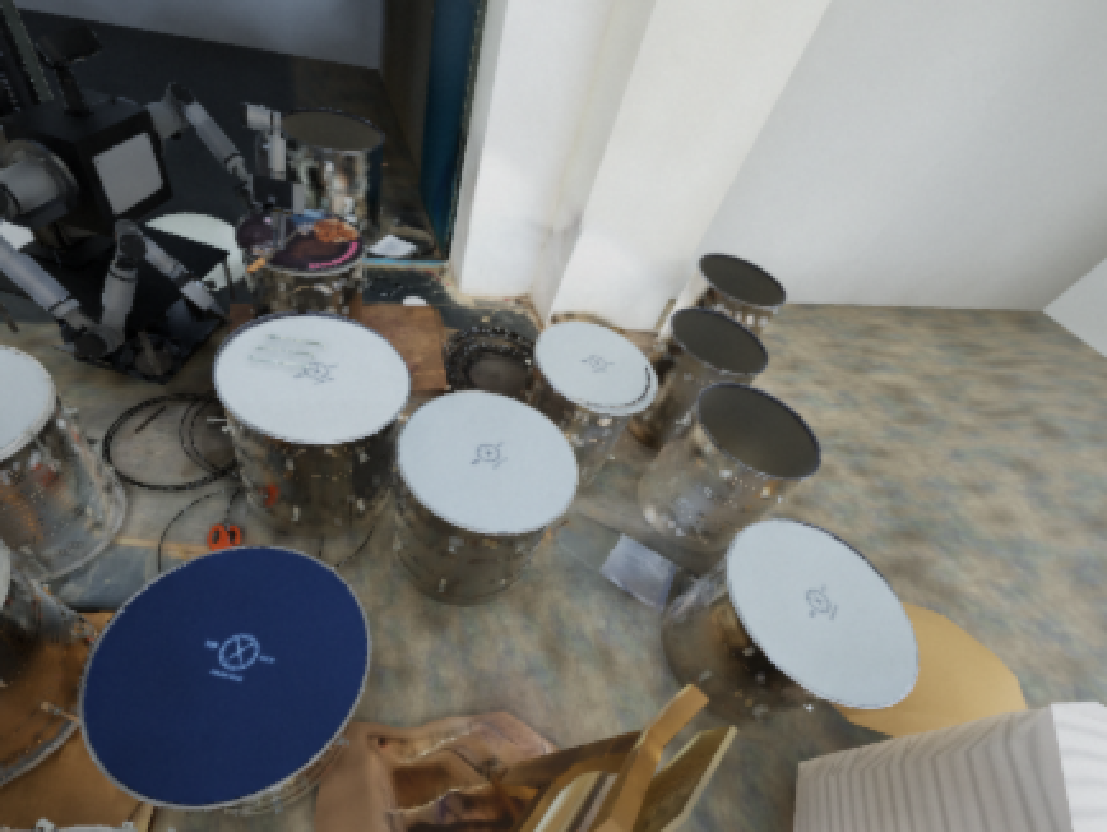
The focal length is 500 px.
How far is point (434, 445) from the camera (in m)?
1.240
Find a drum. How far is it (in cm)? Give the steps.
Position in the image: (212, 667)
Edge pixels: (223, 548), (223, 811)
Span in pixels = 811 − 548 = 263 px
Actual span ≈ 44.8 cm
Distance from the camera = focal length × actual span / span in pixels = 500 × 44.8 / 263 = 85.2 cm
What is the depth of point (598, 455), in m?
1.708
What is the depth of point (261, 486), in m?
1.363
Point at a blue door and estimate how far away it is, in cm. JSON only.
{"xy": [450, 34], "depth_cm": 215.8}
